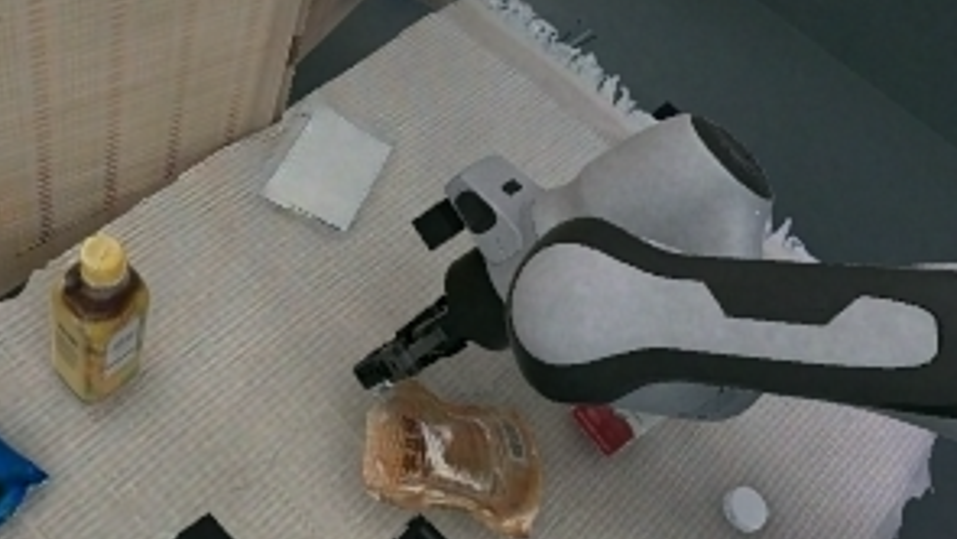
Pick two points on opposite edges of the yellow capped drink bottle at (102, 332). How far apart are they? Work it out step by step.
Real size ≈ 6.8 cm
Opposite edges: (52, 332), (145, 332)
Size in the image = 145 - 52 = 93 px
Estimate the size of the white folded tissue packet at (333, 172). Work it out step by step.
Real size ≈ 10.7 cm
Opposite edges: (282, 138), (366, 194)
Size in the image = √((366 - 282)² + (194 - 138)²) = 101 px
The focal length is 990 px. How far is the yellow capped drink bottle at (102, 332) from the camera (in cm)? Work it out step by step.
Depth = focal length · real size / size in the image = 990 · 6.8 / 93 = 72.4 cm
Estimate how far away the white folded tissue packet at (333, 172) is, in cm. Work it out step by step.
Depth = focal length · real size / size in the image = 990 · 10.7 / 101 = 104.9 cm
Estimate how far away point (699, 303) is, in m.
0.475
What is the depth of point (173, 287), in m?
0.917
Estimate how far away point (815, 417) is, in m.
1.011
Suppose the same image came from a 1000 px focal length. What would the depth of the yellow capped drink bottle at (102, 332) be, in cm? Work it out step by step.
Depth = focal length · real size / size in the image = 1000 · 6.8 / 93 = 73.1 cm
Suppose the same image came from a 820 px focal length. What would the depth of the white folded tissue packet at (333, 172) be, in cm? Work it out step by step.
Depth = focal length · real size / size in the image = 820 · 10.7 / 101 = 86.9 cm
